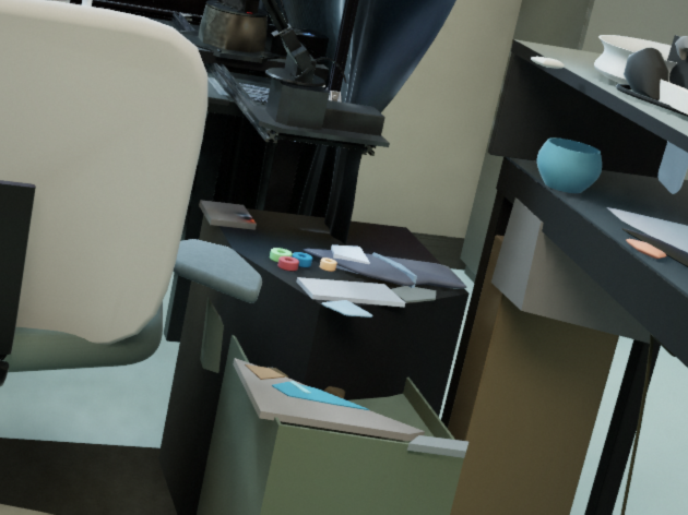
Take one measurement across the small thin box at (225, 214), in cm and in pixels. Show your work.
Actual size ≈ 9.0 cm
Edge pixels: (203, 212), (252, 217)
Size in the image = √((252 − 203)² + (217 − 212)²) = 49 px
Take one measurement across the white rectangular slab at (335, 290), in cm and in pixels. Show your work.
Actual size ≈ 16.7 cm
Edge pixels: (301, 287), (398, 296)
Size in the image = √((398 − 301)² + (296 − 287)²) = 97 px
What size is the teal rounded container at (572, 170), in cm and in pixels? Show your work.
Actual size ≈ 10.7 cm
Edge pixels: (537, 159), (600, 172)
Size in the image = √((600 − 537)² + (172 − 159)²) = 64 px
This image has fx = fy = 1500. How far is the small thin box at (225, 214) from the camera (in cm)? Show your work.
Distance = focal length × actual size / size in the image = 1500 × 9.0 / 49 = 275.5 cm
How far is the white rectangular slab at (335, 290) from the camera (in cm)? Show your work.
Distance = focal length × actual size / size in the image = 1500 × 16.7 / 97 = 258.2 cm
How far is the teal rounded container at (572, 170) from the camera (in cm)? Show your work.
Distance = focal length × actual size / size in the image = 1500 × 10.7 / 64 = 250.8 cm
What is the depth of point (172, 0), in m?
3.380
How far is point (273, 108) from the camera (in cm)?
250.0
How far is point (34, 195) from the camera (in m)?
1.973
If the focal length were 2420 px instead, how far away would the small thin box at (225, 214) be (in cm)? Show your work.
Distance = focal length × actual size / size in the image = 2420 × 9.0 / 49 = 444.5 cm
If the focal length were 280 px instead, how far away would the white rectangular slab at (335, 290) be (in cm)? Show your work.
Distance = focal length × actual size / size in the image = 280 × 16.7 / 97 = 48.2 cm
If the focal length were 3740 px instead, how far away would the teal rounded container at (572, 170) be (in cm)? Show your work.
Distance = focal length × actual size / size in the image = 3740 × 10.7 / 64 = 625.3 cm
